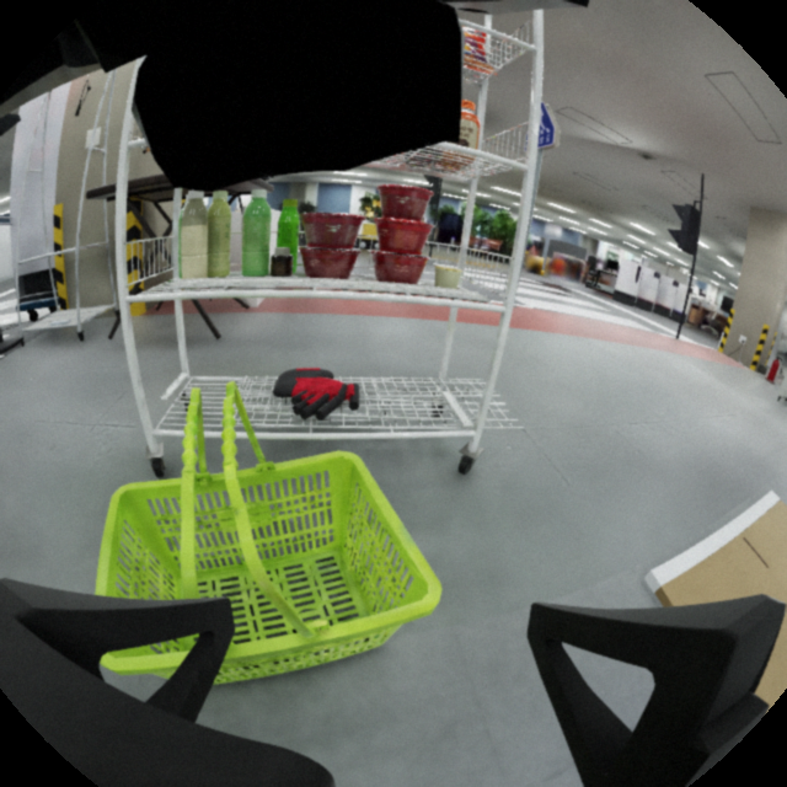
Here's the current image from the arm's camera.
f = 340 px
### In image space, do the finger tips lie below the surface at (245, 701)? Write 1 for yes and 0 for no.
0.

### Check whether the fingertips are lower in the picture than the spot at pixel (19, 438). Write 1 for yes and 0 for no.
1.

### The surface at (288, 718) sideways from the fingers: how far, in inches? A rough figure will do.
5 inches left.

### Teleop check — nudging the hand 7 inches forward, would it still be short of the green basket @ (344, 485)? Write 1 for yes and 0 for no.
1

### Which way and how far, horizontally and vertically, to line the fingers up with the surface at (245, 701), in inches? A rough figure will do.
7 inches left and 11 inches down.

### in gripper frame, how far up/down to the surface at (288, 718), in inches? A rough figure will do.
12 inches down.

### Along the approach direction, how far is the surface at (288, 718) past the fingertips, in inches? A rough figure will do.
8 inches.

